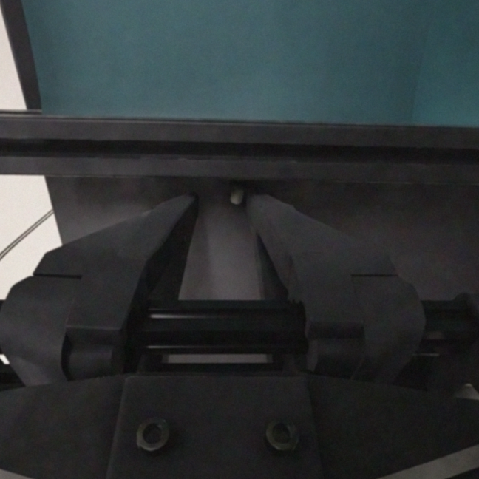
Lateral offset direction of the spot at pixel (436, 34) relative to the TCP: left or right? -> right
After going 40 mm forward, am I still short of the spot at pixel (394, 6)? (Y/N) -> N
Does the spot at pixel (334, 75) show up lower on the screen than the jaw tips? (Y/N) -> N
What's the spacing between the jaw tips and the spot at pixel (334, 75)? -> 62 mm
